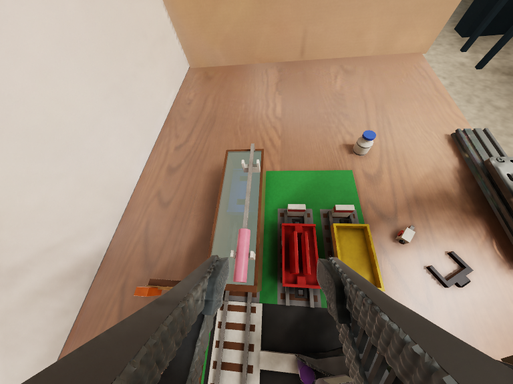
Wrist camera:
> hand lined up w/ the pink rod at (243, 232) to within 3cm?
nope
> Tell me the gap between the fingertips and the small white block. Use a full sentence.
The Euclidean distance from the gripper fingertips to the small white block is 32.7cm.
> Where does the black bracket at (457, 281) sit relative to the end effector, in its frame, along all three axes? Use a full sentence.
The move that takes the tool tip to the black bracket, in its own frame, is 30.2cm to the right, 16.4cm down and 14.5cm forward.
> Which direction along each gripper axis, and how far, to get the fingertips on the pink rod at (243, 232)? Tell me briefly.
Shift 3.3cm to the left, 7.1cm down and 12.7cm forward.
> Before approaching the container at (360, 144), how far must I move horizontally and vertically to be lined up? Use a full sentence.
Centering the claw on the container means moving it 20.4cm to the right and 1.9cm up.
